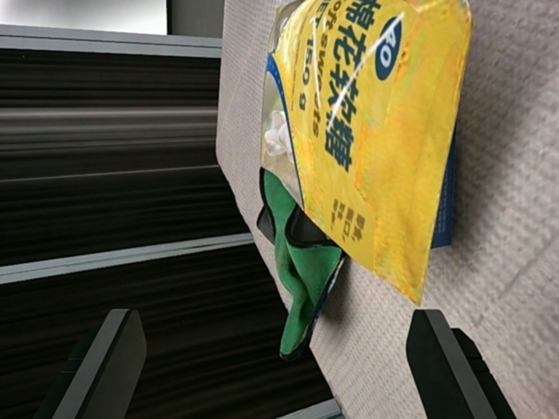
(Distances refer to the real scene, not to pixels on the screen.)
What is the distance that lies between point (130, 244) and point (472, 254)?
85.8 centimetres

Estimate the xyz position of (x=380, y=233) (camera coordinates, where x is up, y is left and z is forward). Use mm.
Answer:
(-15, -64, 236)

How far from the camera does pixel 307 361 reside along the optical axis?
0.758 metres

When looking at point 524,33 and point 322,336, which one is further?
point 322,336

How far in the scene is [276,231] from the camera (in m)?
0.500

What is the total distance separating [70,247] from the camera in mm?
900

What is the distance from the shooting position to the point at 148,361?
71.5 centimetres

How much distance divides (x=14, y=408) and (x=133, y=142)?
2.112 feet

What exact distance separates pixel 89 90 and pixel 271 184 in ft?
2.417

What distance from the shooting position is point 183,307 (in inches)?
32.84

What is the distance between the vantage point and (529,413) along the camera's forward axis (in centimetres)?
23.1

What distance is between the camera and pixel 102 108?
3.283 feet

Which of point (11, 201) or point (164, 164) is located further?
point (164, 164)

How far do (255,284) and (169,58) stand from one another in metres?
0.705

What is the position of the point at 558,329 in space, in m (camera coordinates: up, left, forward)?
(-0.067, -0.156, 0.209)

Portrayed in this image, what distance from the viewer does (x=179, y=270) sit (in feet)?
3.030

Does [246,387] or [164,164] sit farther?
[164,164]

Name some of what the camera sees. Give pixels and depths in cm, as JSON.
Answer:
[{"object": "yellow marshmallow bag", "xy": [386, 145], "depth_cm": 20.7}]
